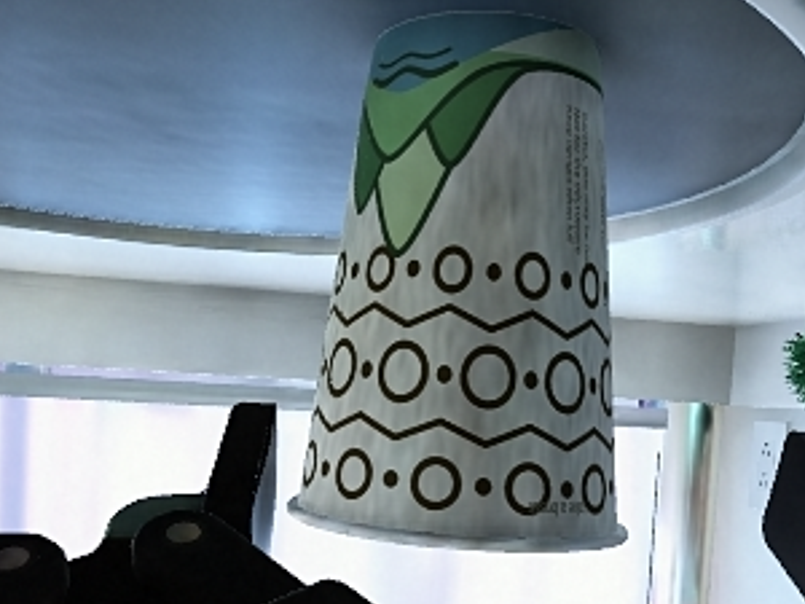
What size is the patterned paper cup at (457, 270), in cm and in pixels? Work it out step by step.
True span ≈ 12.3 cm
Endpoints: (457, 11), (457, 549)
Span in pixels = 549 - 11 = 538 px
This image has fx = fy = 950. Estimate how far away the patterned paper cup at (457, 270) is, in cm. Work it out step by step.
Distance = focal length * true span / span in pixels = 950 * 12.3 / 538 = 21.7 cm
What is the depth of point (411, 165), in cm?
22.0
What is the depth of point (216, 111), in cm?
31.1
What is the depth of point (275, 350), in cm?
114.4
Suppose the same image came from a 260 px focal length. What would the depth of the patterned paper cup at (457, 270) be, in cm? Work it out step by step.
Distance = focal length * true span / span in pixels = 260 * 12.3 / 538 = 5.9 cm
